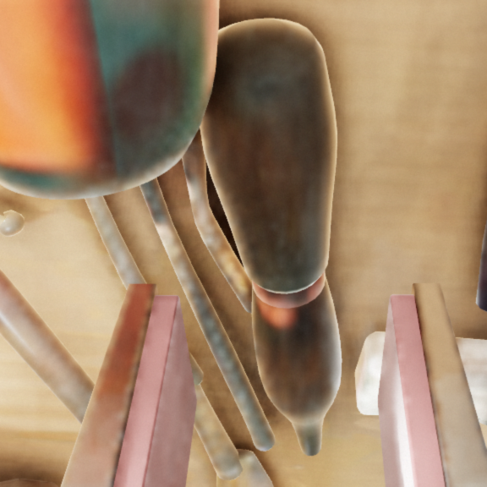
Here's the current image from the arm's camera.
Operator: How far off are the gripper fingertips from the long thin grey rod at [263, 431]?
Robot: about 69 mm
Operator: Determine if point [4, 462] is positioned left of the end effector. Reply YES or NO.
Robot: YES
Operator: In 3D, how far are the fingertips from the dark brown screwdriver at [272, 178]?
Robot: about 24 mm
Operator: how far ahead along the gripper direction is point [4, 462]
Robot: about 34 mm
